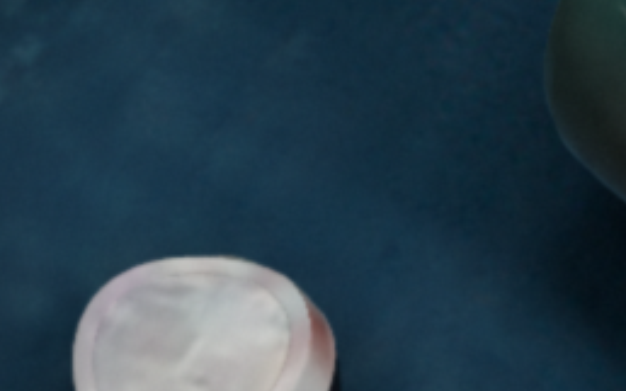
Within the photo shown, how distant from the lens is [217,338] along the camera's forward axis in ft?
2.070

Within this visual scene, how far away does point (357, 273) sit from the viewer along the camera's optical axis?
66.8 centimetres

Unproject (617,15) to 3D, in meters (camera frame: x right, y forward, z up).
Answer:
(0.044, 0.612, 0.026)

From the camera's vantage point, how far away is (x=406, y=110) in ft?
2.238

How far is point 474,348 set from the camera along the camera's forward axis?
65.5 cm

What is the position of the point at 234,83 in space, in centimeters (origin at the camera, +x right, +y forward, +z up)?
(-1.3, 69.4, 1.8)

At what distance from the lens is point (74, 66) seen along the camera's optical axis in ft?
2.310

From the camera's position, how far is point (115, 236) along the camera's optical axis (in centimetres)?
68.3

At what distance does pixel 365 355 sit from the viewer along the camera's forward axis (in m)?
0.659

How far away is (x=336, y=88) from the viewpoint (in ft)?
2.257

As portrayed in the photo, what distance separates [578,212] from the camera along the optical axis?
26.11 inches

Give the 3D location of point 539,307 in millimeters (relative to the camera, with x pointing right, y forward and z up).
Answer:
(35, 656, -17)
